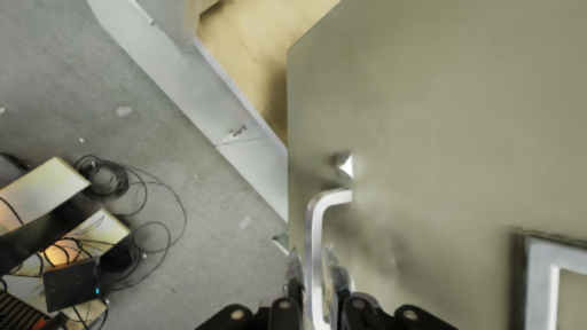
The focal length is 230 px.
**Question:** The spot at (495, 178) or the spot at (323, 30): which one is nearer the camera?
**Answer:** the spot at (495, 178)

**Question:** Okay, the spot at (273, 59) versus the spot at (29, 273): which one's closer to the camera?
**Answer:** the spot at (273, 59)

**Question:** If I'm looking through this camera, how far away is the spot at (516, 249)?
**Answer:** 8.0 cm

**Question:** Which is nearer to us in this shot, the spot at (550, 329) or the spot at (376, 183)?
**Answer:** the spot at (550, 329)

**Question:** How far apart are the spot at (273, 59) and the spot at (550, 329) in real space, point to point?
**Answer:** 37.8 cm

